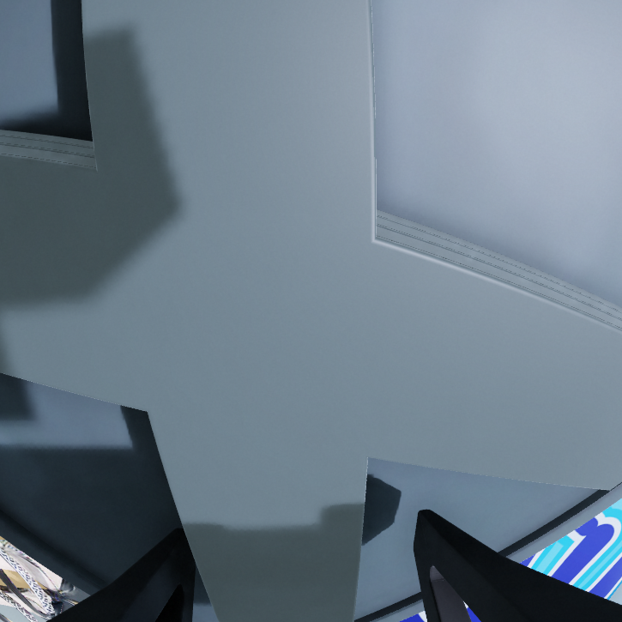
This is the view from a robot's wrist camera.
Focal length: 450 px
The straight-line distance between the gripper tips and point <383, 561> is 3.7 cm.
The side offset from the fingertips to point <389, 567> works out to 2.8 cm to the right.
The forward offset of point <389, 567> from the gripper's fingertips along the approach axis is 1.4 cm.
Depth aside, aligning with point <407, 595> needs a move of 3.8 cm to the right and 4.7 cm down.
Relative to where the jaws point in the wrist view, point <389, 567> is 2.7 cm down.
